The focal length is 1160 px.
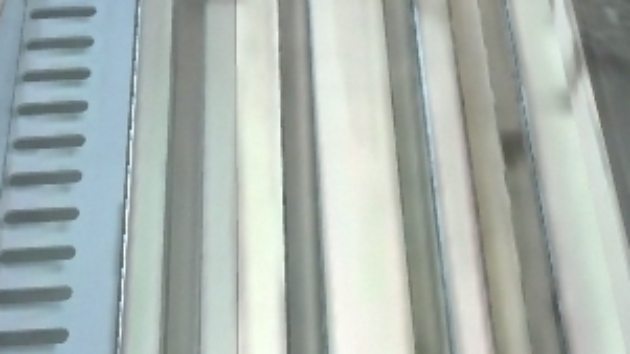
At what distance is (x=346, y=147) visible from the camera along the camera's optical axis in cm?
30.3

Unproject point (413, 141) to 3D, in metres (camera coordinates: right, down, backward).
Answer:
(0.027, -0.010, -0.314)

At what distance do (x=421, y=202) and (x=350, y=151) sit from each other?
0.02m

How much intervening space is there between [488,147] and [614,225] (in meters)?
0.05

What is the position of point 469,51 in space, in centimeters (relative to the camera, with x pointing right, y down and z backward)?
(4.6, -3.7, -34.0)

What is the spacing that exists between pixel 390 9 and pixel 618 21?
0.07 meters

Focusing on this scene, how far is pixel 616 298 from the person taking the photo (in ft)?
0.96

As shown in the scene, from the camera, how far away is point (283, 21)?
337 millimetres

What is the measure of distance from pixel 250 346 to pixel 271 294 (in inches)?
0.56

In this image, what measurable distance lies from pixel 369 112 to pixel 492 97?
44 mm

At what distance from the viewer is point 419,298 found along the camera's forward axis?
29.0 centimetres

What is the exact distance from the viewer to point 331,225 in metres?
0.29

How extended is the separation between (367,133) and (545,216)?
0.05 metres

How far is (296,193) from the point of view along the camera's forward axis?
307 millimetres

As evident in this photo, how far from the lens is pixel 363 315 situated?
0.28 metres

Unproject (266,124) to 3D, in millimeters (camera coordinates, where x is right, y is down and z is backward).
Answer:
(-13, -14, -308)

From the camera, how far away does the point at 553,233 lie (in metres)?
0.31

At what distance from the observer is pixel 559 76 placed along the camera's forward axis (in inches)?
13.18
